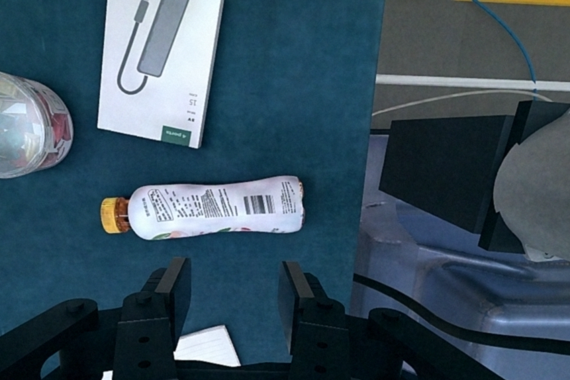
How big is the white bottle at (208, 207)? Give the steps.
Actual span ≈ 20.0 cm
Edges: (115, 213), (301, 203)
Span in pixels = sqrt((301 - 115)^2 + (213 - 203)^2) = 186 px
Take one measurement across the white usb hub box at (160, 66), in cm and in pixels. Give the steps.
Actual span ≈ 11.2 cm
Edges: (102, 57), (211, 74)
Span in pixels = sqrt((211 - 102)^2 + (74 - 57)^2) = 110 px
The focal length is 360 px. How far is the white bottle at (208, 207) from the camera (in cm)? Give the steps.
Distance = focal length * actual span / span in pixels = 360 * 20.0 / 186 = 38.7 cm
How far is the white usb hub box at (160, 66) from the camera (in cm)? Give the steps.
Distance = focal length * actual span / span in pixels = 360 * 11.2 / 110 = 36.7 cm
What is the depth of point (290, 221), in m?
0.384
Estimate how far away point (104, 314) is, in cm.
11.1
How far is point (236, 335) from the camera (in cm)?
49.0
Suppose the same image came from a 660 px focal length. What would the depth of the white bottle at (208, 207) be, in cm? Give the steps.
Distance = focal length * actual span / span in pixels = 660 * 20.0 / 186 = 71.0 cm
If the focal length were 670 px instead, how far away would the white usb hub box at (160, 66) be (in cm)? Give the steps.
Distance = focal length * actual span / span in pixels = 670 * 11.2 / 110 = 68.2 cm
